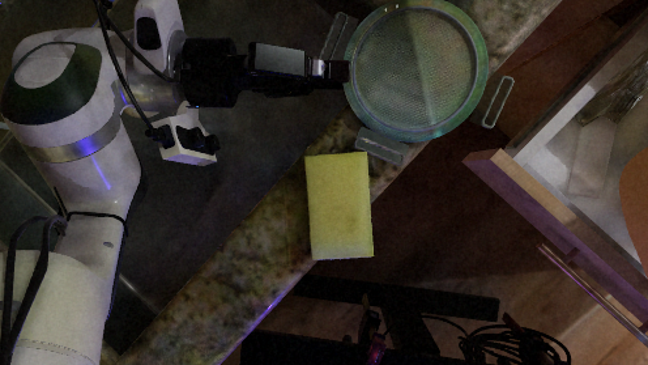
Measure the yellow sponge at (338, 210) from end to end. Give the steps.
Real size ≈ 11.3 cm
Edges: (335, 154), (342, 258)
Apparent size = √((342 − 335)² + (258 − 154)²) = 104 px
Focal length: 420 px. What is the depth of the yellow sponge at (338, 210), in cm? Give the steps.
Depth = focal length × real size ÷ apparent size = 420 × 11.3 ÷ 104 = 45.6 cm
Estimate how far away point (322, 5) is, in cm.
59.4
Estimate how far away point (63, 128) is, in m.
0.372
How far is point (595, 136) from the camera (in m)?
0.548
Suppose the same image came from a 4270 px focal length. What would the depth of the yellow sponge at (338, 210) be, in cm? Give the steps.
Depth = focal length × real size ÷ apparent size = 4270 × 11.3 ÷ 104 = 464.0 cm
